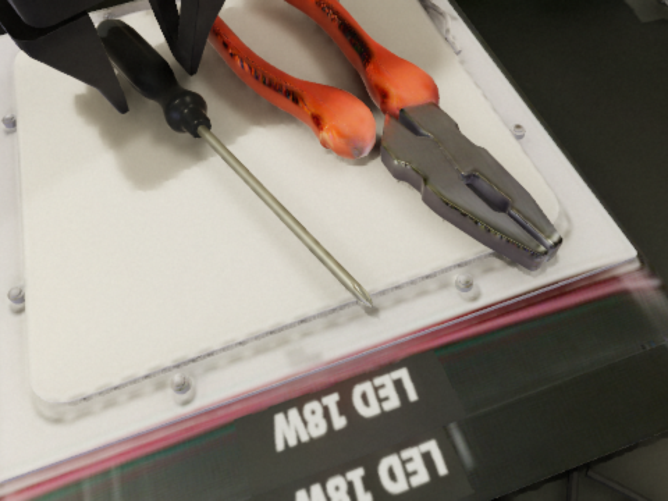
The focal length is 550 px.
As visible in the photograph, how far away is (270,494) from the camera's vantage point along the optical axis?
155mm

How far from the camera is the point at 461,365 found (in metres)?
0.170

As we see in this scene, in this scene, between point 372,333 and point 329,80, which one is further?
point 329,80

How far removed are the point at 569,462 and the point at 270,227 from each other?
0.387ft

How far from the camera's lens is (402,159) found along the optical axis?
0.622ft

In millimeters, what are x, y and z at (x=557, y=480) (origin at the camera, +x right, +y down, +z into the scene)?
(72, 74, 176)

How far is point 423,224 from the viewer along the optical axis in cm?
19.0

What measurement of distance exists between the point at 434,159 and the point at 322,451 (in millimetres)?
101

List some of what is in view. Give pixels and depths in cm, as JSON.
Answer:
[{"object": "orange handled pliers", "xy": [476, 196], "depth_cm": 18.0}, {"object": "black handled screwdriver", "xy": [128, 64], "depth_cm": 22.2}]

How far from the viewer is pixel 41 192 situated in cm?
21.1

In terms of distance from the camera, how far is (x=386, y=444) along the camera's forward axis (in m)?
0.160

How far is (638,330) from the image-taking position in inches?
6.75

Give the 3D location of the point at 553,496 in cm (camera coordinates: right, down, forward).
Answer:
(7.0, 7.8, 17.4)

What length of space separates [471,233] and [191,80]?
0.137m

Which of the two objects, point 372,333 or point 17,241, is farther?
point 17,241

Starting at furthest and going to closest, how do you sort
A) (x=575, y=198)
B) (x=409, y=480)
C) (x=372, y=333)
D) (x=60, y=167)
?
(x=60, y=167), (x=575, y=198), (x=372, y=333), (x=409, y=480)

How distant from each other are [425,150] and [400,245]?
0.113 ft

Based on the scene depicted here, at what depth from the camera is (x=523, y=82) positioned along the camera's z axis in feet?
0.881
